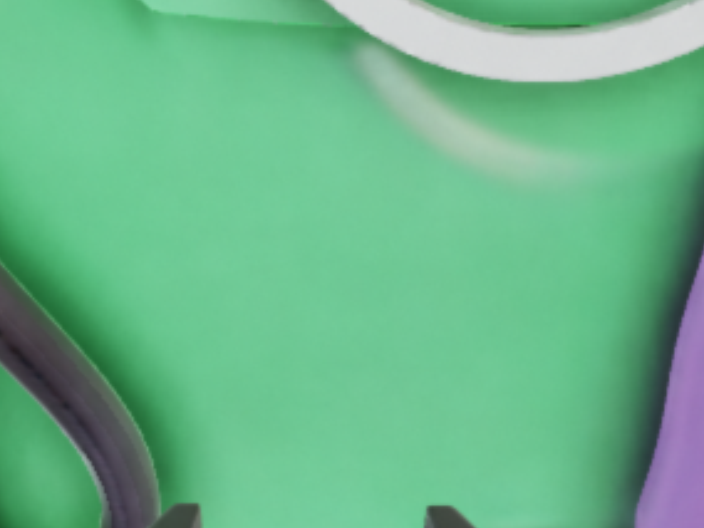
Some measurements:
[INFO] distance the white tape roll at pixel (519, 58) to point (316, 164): 3.3 centimeters
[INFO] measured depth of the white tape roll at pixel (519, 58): 13.4 centimeters
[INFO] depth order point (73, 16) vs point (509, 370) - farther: point (509, 370)
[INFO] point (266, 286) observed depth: 16.0 centimeters
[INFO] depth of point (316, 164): 15.2 centimeters
